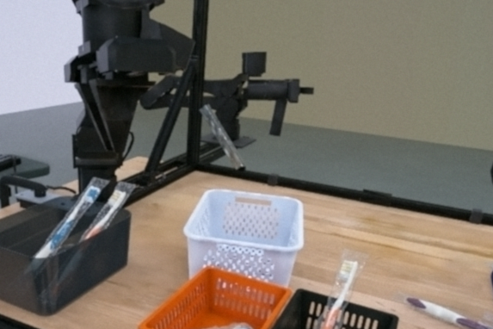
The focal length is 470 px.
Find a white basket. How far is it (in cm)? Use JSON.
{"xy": [282, 251], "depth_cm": 56.7}
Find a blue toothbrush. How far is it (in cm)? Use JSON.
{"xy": [95, 188], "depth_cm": 69.6}
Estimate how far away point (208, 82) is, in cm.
135.1
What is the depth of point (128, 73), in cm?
43.7
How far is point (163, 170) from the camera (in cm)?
113.7
